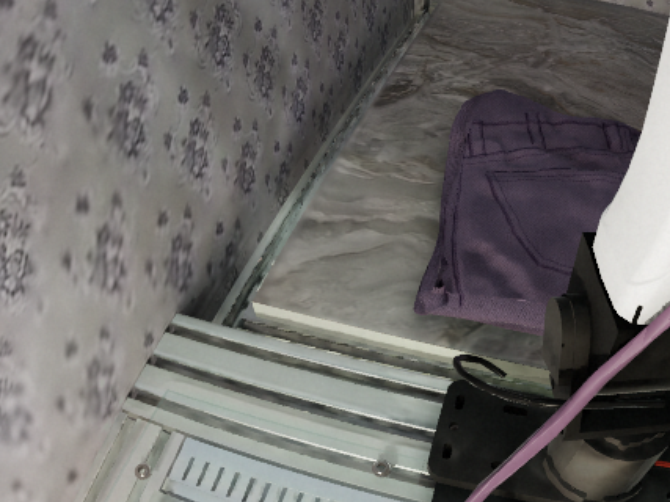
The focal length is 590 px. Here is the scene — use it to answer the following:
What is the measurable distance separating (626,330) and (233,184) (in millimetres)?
360

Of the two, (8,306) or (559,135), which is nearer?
(8,306)

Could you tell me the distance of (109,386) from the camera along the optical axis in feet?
1.227

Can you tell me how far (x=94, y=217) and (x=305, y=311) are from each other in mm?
171

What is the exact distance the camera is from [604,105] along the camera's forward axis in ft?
1.964

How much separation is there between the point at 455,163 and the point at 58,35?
0.353m

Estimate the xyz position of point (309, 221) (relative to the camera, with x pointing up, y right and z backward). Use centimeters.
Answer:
(2.5, -2.2, -50.1)

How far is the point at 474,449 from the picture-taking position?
1.072 ft

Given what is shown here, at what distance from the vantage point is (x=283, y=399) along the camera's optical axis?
396 mm

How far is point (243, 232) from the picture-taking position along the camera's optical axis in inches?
20.98

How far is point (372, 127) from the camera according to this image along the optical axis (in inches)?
23.26

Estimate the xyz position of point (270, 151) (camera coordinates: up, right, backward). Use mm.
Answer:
(94, -62, -550)

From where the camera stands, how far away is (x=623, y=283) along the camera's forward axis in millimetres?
208

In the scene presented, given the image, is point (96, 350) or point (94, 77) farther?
point (96, 350)

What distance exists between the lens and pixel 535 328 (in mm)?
390

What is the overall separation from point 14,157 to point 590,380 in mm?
288

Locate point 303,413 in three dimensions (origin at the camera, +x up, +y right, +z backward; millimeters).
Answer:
(-106, -22, -377)

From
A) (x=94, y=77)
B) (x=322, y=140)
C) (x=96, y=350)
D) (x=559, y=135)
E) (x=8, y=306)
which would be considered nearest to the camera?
(x=8, y=306)

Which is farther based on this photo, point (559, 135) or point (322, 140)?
point (322, 140)

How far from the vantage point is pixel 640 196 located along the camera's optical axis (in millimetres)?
202

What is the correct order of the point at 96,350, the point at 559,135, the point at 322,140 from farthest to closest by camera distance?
1. the point at 322,140
2. the point at 559,135
3. the point at 96,350

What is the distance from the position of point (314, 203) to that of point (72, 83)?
26.3 centimetres

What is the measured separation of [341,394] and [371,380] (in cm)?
2.6
